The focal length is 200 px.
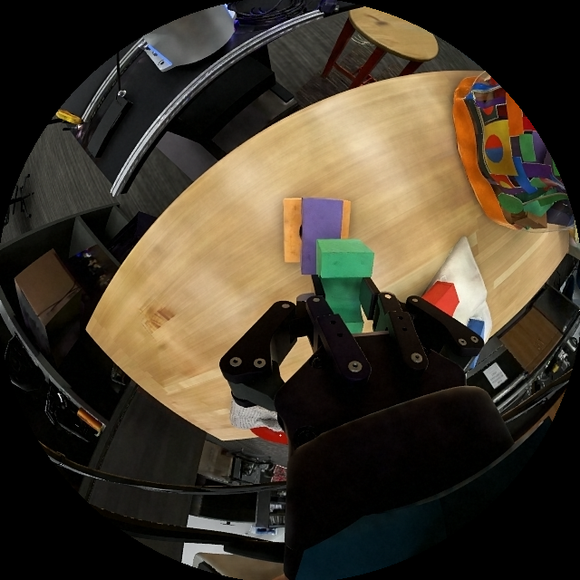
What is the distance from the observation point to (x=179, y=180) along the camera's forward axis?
1043mm

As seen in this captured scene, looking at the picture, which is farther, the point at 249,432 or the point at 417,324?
the point at 249,432

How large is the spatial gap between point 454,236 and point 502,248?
16.0cm

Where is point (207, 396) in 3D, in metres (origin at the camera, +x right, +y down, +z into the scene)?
(-0.198, 0.257, 0.415)

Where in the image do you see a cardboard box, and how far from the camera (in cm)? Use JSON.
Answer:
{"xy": [62, 303], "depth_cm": 42.5}

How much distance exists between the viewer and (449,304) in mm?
219

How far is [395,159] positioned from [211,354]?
42.3 centimetres

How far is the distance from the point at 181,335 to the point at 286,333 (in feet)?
0.97

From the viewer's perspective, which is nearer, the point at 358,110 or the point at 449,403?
the point at 449,403

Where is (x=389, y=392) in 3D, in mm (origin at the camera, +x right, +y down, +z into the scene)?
(36, 38, 61)

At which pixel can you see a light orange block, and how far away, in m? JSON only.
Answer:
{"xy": [294, 220], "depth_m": 0.213}

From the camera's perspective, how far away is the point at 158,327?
0.32 meters

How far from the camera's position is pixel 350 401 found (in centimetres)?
6.0

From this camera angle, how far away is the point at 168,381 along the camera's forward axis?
39.8 cm

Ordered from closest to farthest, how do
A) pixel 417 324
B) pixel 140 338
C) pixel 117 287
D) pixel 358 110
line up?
pixel 417 324, pixel 358 110, pixel 117 287, pixel 140 338

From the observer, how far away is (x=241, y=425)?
391 mm

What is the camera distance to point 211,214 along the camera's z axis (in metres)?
0.23

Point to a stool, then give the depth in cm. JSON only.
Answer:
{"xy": [326, 71], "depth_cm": 63.3}

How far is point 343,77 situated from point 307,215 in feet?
4.52

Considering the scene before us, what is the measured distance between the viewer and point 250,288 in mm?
277
